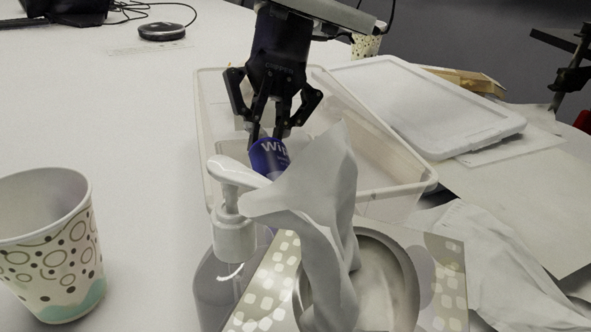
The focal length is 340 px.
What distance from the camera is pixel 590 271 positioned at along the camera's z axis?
0.366 metres

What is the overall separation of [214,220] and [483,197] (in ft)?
1.063

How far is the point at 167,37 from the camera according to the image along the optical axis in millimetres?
1007

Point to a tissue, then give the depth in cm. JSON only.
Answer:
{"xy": [324, 196], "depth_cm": 15.0}

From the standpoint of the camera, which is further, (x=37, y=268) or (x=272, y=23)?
(x=272, y=23)

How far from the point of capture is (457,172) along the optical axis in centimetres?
43.4

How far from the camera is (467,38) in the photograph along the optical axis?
1.746 meters

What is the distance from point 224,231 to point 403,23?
2.134 meters

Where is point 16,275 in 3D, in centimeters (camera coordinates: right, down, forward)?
(-19.7, 7.7, 24.2)

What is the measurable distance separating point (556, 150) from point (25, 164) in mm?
756

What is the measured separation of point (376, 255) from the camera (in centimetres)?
22.0

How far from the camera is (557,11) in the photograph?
55.86 inches

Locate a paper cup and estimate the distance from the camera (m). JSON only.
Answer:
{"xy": [63, 289], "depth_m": 0.267}

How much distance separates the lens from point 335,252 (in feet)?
0.373

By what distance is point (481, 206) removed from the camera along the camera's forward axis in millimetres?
379

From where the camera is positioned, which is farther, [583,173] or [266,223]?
[583,173]

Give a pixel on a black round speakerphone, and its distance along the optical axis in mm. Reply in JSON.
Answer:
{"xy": [169, 34], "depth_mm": 1008}

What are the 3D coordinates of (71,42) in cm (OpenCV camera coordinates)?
(-62.8, -34.5, 96.1)

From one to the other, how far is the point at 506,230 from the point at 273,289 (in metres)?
0.272

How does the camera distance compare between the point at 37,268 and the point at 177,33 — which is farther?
the point at 177,33
